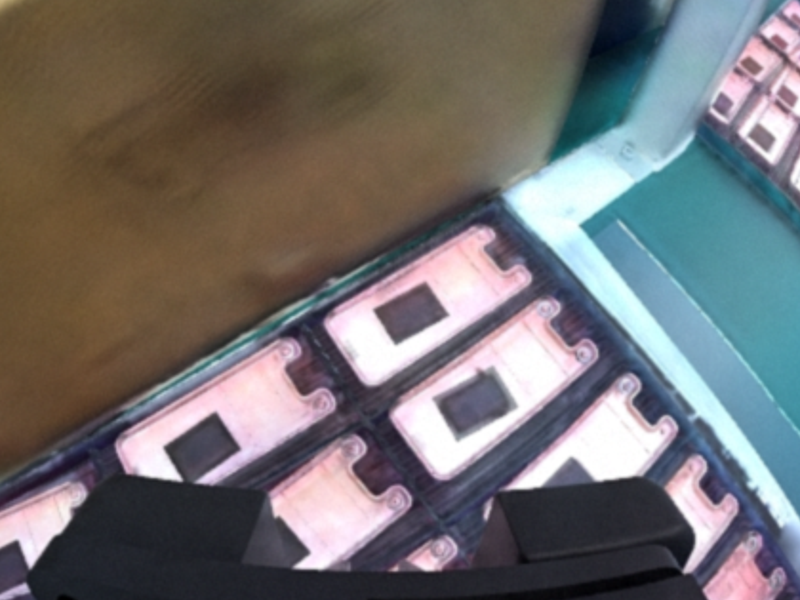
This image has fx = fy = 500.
Operator: What's the approach distance from the fingertips to point [480, 50]?
Robot: It's 95 millimeters.
Operator: I wonder which is closer to the gripper fingertips, point [532, 439] or point [799, 233].
Robot: Point [532, 439] is nearer.
Operator: Sideways distance, fingertips to point [480, 50]?
Robot: 42 millimeters right, roughly.
Operator: In the wrist image, what vertical offset does point [480, 50] have from the end effector's pointing axis?
Robot: It's 162 millimeters up.
